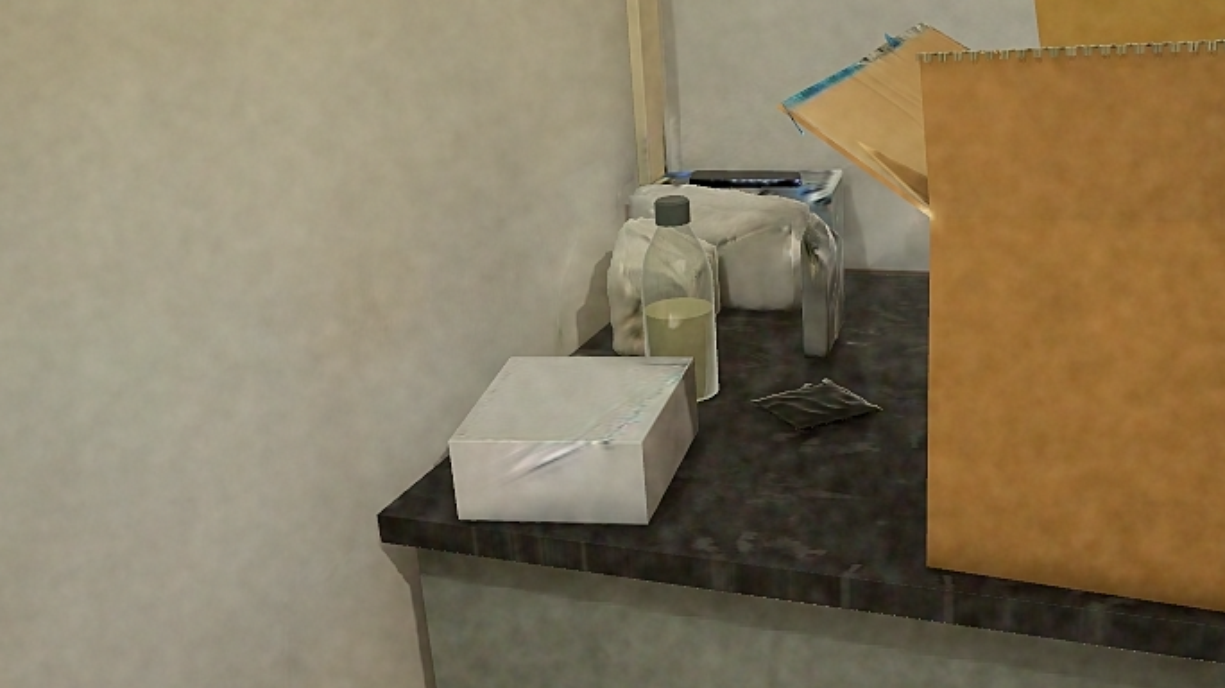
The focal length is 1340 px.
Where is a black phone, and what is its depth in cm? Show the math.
Location: (785, 176)
Endpoints: (689, 179), (801, 179)
Span in the image = 801 - 689 = 112 px
True span ≈ 11.8 cm
Distance from the camera = focal length · true span / span in the image = 1340 · 11.8 / 112 = 141.2 cm
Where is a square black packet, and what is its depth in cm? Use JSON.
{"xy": [824, 404], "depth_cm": 110.2}
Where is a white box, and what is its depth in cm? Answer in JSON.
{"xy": [514, 468], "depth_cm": 95.4}
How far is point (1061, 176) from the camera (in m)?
0.727
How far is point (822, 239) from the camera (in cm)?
122.9
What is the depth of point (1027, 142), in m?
0.725
